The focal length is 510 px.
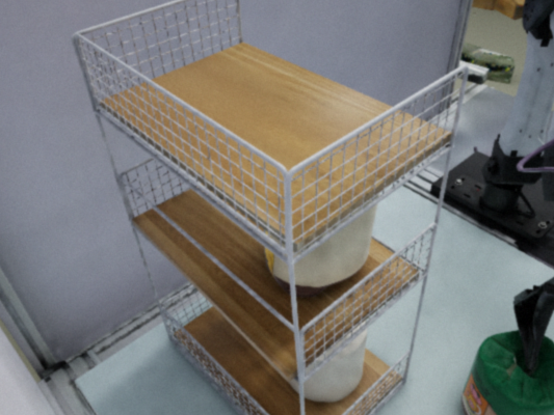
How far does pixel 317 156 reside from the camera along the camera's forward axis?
0.316m

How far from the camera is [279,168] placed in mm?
310

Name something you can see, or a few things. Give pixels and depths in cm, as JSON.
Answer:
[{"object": "white wire shelf", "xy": [299, 354], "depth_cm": 43.4}, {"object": "green paper roll", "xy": [493, 385], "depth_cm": 58.7}]

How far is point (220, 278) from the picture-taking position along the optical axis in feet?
1.812

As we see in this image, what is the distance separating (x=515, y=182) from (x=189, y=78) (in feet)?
1.974

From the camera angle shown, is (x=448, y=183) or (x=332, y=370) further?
(x=448, y=183)

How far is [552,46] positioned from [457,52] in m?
0.480

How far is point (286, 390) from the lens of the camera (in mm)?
706

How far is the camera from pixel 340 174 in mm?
411

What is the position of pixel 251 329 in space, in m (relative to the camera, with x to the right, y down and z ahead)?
(-0.026, 0.120, 0.501)

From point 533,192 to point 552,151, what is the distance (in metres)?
0.383

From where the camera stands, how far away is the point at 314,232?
0.364 metres

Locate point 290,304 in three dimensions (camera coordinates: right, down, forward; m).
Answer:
(0.014, 0.100, 0.522)

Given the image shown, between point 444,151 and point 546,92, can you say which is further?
point 546,92

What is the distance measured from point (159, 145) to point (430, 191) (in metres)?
0.729

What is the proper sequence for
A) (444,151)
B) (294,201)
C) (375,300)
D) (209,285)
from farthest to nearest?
(209,285)
(375,300)
(444,151)
(294,201)

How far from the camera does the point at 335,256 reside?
1.598ft

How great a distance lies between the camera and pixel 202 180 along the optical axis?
1.396ft
